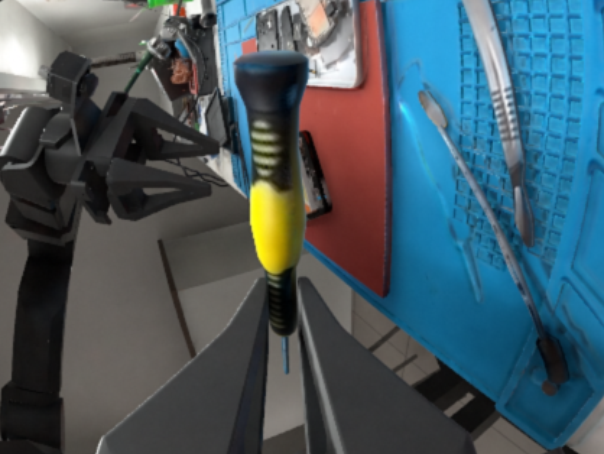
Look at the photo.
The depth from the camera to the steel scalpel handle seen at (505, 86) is 0.121 m.
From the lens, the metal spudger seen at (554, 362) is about 0.124 m away.
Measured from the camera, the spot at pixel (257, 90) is 0.064 m away.
